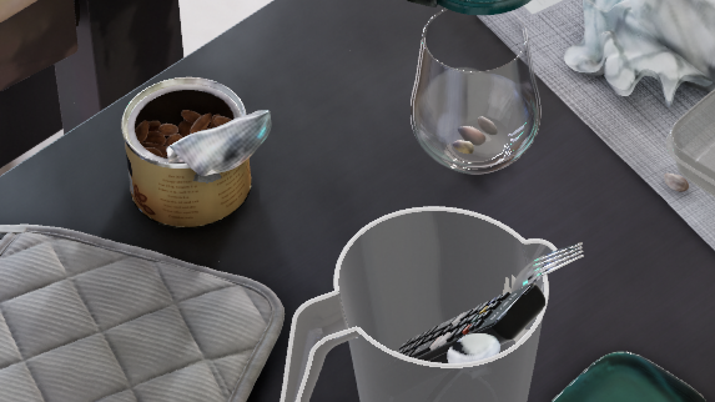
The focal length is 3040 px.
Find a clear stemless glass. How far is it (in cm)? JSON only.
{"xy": [500, 119], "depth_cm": 205.1}
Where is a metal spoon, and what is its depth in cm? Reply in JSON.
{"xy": [472, 343], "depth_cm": 181.3}
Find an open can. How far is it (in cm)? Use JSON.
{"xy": [206, 164], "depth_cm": 202.1}
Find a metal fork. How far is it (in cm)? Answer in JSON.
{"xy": [559, 254], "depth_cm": 187.5}
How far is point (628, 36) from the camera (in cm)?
216.2
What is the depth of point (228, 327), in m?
1.979
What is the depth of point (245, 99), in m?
2.164
